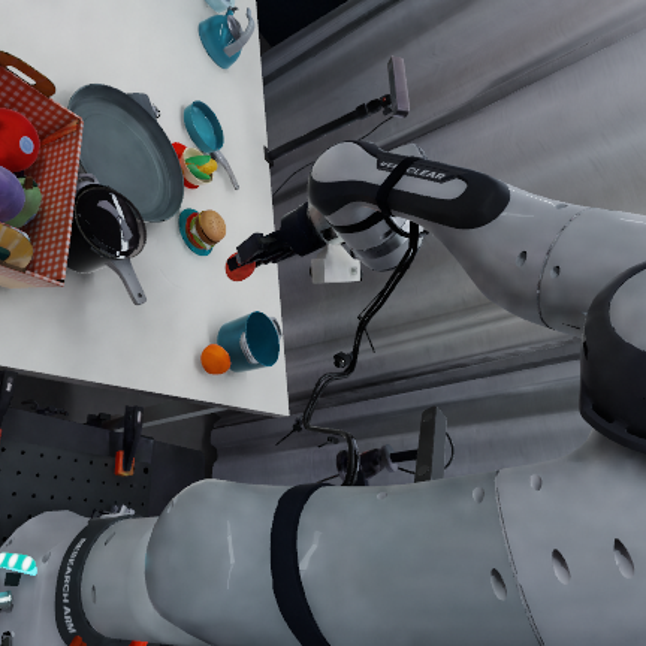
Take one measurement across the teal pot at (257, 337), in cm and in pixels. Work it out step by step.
Real size: about 10.6 cm
Edge pixels: (241, 317), (261, 367)
Size in pixels = sqrt((261 - 241)^2 + (367 - 317)^2) = 54 px
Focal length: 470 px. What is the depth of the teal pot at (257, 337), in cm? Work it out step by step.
Distance from the camera = focal length * real size / size in pixels = 470 * 10.6 / 54 = 92.3 cm
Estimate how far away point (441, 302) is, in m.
1.50
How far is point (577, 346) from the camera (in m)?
1.25
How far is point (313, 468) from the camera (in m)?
1.59
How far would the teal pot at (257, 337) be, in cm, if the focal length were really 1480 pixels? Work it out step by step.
Distance from the camera = focal length * real size / size in pixels = 1480 * 10.6 / 54 = 290.5 cm
